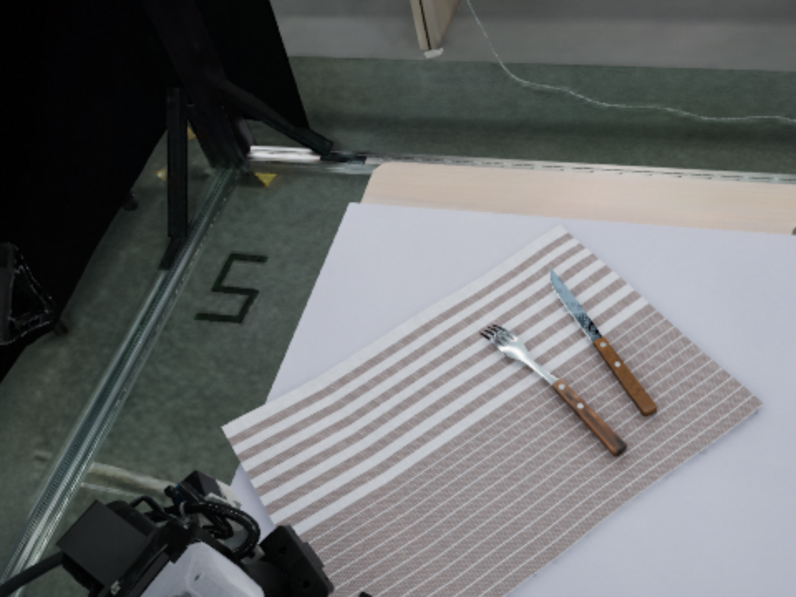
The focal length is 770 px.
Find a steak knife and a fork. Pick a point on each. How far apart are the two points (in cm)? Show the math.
Steak knife: at (621, 368), depth ≈ 77.5 cm
Fork: at (518, 352), depth ≈ 80.2 cm
Gap in the image plane ≈ 10.1 cm
Depth gap = 80.2 - 77.5 = 2.7 cm
Distance = sqrt(gap in the image plane^2 + depth gap^2) = sqrt(10.1^2 + 2.7^2) = 10.5 cm
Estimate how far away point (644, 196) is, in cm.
95.0
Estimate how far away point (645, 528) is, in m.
0.689
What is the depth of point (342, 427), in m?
0.796
